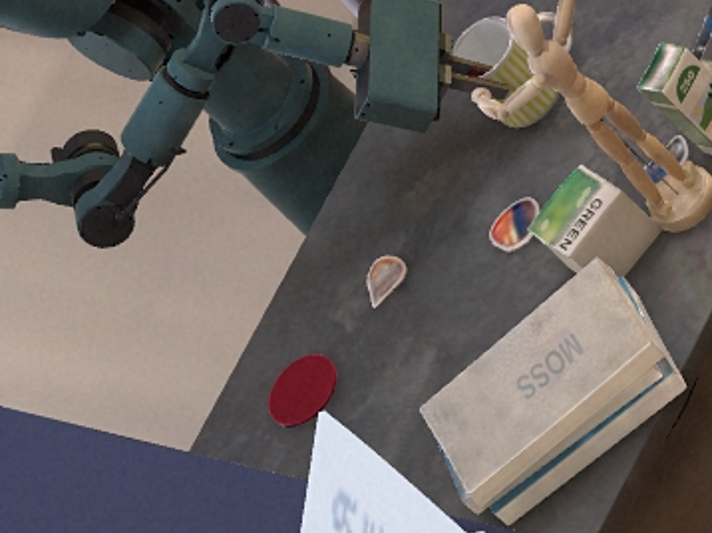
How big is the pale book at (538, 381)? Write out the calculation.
Physical size ~ 23.5 cm
Opposite edges: (447, 457), (633, 304)
Size in pixels = sqrt((633 - 447)**2 + (457 - 304)**2) = 241 px
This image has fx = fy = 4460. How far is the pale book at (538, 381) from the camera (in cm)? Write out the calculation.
Distance from the camera = focal length * physical size / size in pixels = 4460 * 23.5 / 241 = 434.9 cm
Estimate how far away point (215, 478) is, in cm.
395.1
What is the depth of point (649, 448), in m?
4.31
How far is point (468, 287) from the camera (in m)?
4.55
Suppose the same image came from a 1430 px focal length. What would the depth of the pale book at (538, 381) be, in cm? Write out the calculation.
Distance from the camera = focal length * physical size / size in pixels = 1430 * 23.5 / 241 = 139.4 cm
